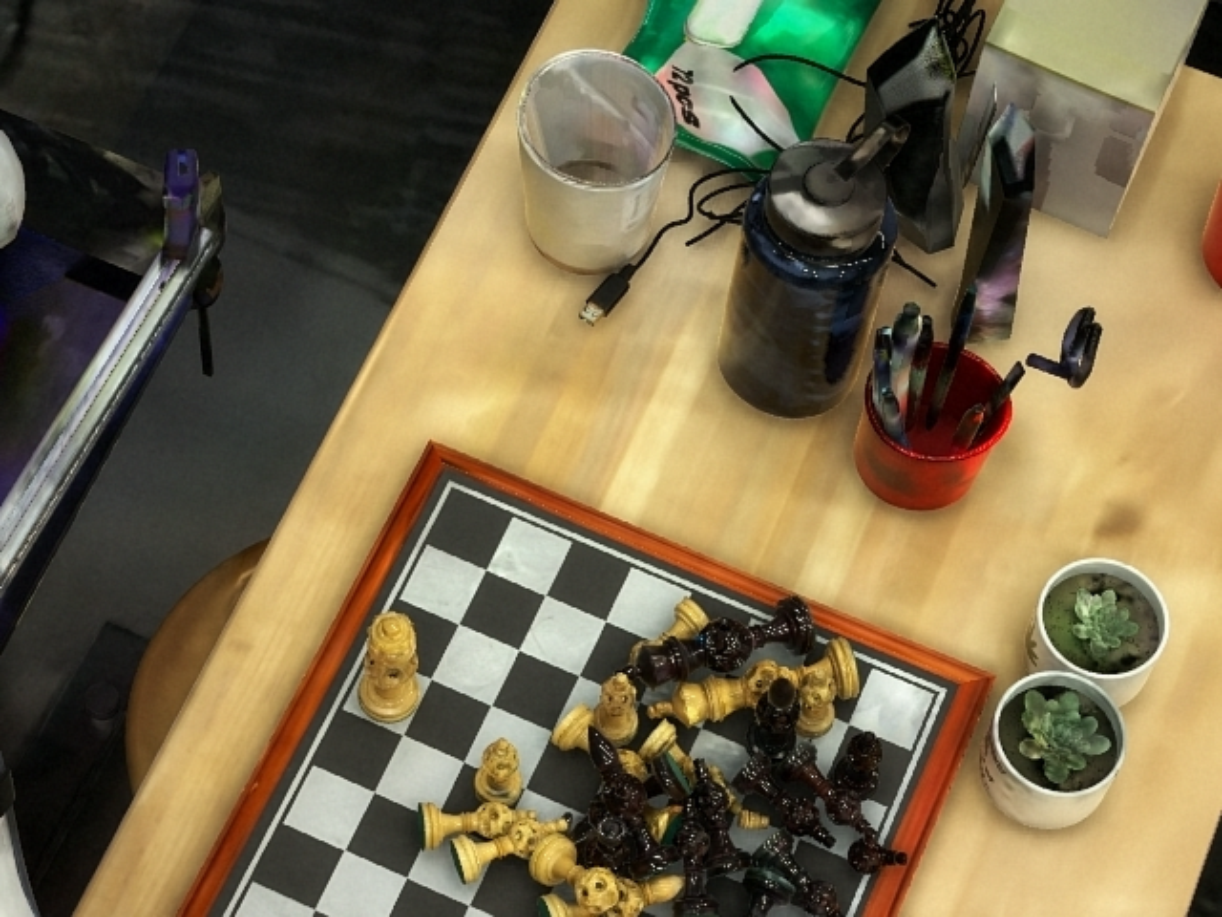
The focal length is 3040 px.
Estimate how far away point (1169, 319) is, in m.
1.978
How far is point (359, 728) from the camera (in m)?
1.792
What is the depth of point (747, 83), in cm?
200.1
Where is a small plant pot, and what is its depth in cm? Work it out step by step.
Pixel: (1049, 753)
Edge pixels: (1016, 821), (1086, 680)
Size in pixels = sqrt((1086 - 1016)^2 + (821 - 680)^2) = 157 px
Real size: about 9.4 cm
Distance from the camera = focal length * real size / size in pixels = 3040 * 9.4 / 157 = 182.0 cm
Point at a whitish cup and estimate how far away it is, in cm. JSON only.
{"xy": [610, 117], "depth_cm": 193.7}
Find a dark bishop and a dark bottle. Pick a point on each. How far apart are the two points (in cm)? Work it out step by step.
Dark bishop: pixel (617, 791), depth: about 172.8 cm
Dark bottle: pixel (789, 323), depth: about 181.8 cm
Gap across the image: about 28.9 cm
Depth gap = 181.8 - 172.8 = 9.0 cm
Distance = sqrt(gap across the image^2 + depth gap^2) = sqrt(28.9^2 + 9.0^2) = 30.3 cm
